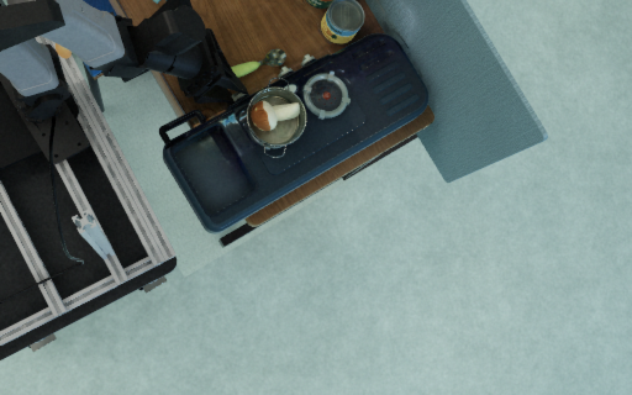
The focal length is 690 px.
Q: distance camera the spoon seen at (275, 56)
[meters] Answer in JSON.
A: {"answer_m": 1.223}
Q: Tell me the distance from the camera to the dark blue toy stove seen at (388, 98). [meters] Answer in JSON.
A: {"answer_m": 1.216}
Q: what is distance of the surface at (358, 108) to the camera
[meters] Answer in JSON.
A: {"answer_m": 1.198}
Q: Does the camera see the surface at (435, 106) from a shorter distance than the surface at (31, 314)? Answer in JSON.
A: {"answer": false}
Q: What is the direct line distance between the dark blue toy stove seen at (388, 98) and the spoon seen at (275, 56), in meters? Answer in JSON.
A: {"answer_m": 0.214}
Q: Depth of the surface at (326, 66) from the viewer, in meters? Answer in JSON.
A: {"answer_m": 1.197}
